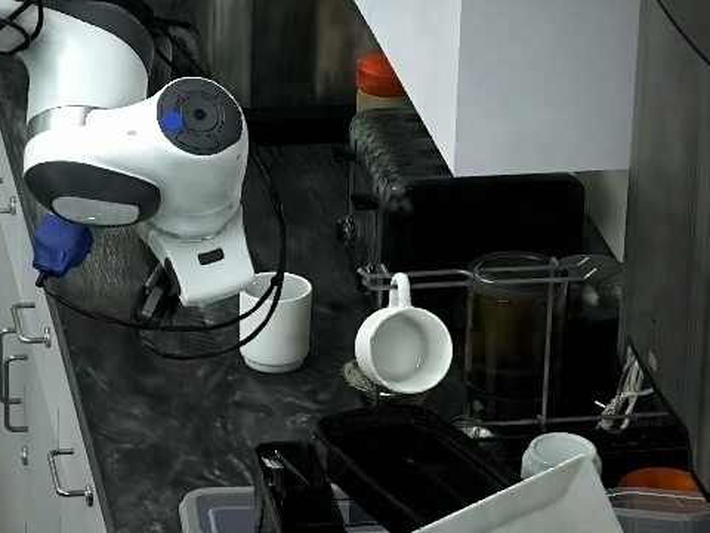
the wall cupboard door near 426,40 to the white cup near 391,351 straight line: 0.29 m
far object the wall cupboard door near 426,40 vs point 234,301: Point 234,301
distance from camera to the white cup near 391,351: 3.30 m
point 444,216 camera depth: 3.90 m
